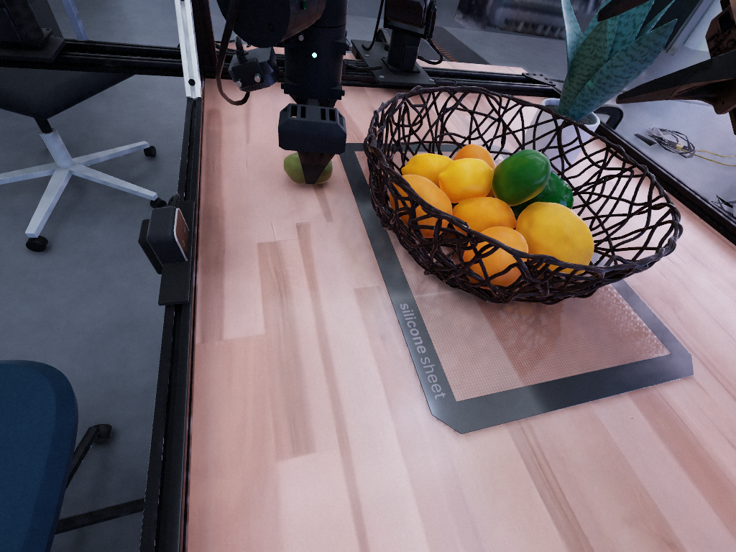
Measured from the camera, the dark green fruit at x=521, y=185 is 36cm away.
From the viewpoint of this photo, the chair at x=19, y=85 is 108cm away.
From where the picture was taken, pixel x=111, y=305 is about 120cm away.
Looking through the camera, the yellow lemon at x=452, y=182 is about 38cm away.
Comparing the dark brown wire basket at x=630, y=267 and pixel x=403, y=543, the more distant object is the dark brown wire basket at x=630, y=267.
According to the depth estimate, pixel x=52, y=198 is 133cm from the camera.
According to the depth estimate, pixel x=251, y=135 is 50cm from the camera.
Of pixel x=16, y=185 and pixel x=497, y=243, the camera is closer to pixel x=497, y=243.
